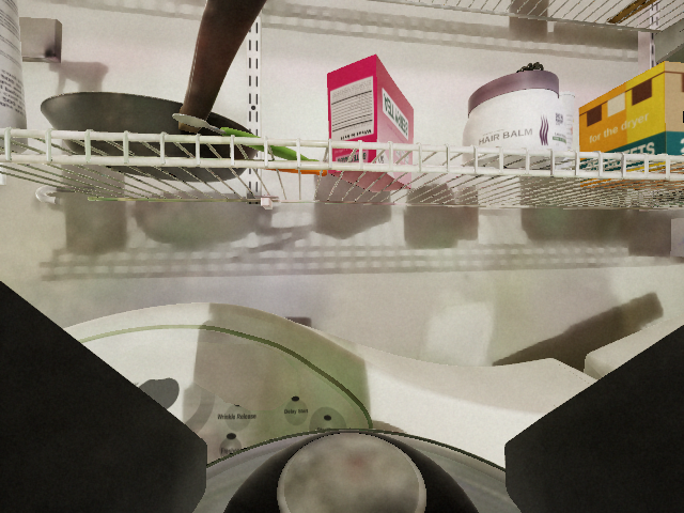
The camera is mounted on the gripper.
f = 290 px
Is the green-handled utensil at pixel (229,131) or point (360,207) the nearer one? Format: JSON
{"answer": "green-handled utensil at pixel (229,131)"}
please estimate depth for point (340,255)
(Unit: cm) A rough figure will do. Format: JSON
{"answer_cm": 56}
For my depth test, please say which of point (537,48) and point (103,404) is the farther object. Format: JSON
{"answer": "point (537,48)"}
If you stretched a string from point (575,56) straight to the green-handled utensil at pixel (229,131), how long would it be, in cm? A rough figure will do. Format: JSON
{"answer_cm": 80}
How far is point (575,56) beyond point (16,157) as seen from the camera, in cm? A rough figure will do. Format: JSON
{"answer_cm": 42}
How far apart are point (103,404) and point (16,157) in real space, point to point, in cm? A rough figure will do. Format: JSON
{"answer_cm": 27}
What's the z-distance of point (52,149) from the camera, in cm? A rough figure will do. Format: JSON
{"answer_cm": 49}
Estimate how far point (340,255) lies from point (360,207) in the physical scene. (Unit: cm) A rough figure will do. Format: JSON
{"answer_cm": 10}
